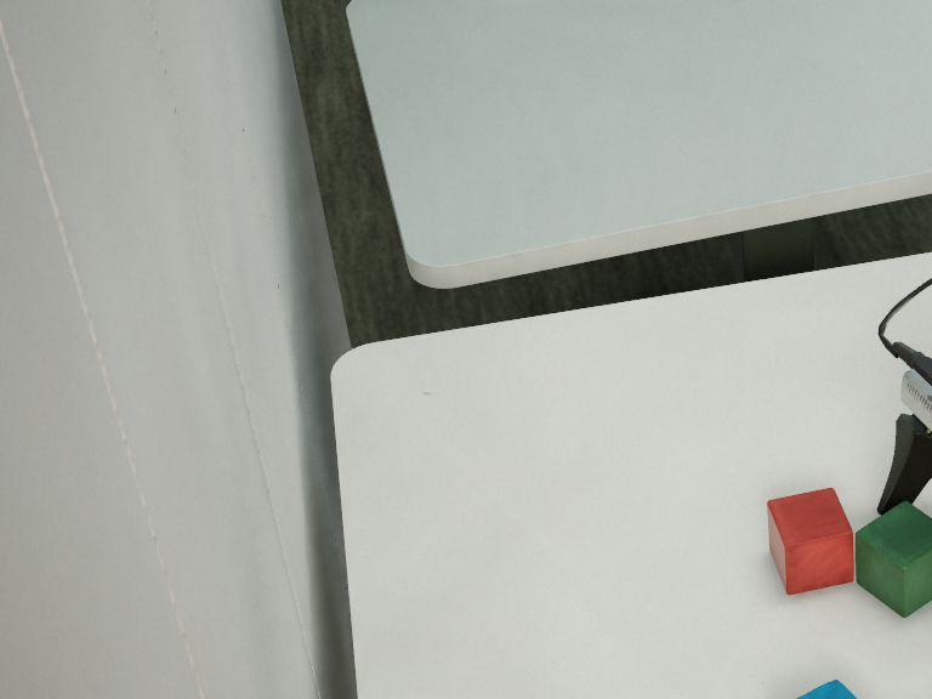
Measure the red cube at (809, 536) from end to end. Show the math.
Physical span ≈ 6.8 cm
Endpoints: (801, 494), (821, 588)
Apparent span = sqrt((821 - 801)^2 + (588 - 494)^2) = 96 px
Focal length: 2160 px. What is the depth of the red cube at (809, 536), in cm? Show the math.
Distance from the camera = focal length * physical span / apparent span = 2160 * 6.8 / 96 = 153.0 cm
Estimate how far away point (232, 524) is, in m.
1.17
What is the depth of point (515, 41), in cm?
216.2
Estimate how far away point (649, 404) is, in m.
1.70
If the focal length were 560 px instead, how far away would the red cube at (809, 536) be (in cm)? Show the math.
Distance from the camera = focal length * physical span / apparent span = 560 * 6.8 / 96 = 39.7 cm
